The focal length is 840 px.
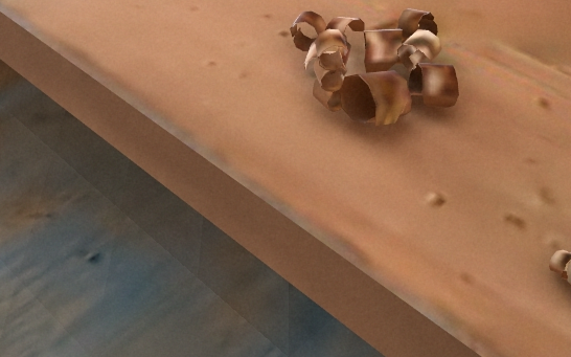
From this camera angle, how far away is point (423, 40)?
22.7 cm

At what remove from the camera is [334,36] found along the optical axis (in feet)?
0.700

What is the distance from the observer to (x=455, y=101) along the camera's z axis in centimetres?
22.4

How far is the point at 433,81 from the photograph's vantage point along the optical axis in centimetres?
22.1

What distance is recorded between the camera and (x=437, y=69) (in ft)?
0.729

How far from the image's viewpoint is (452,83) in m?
0.221

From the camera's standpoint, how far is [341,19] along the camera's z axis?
9.21 inches

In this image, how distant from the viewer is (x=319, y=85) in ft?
0.732

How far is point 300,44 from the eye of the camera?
0.237 m
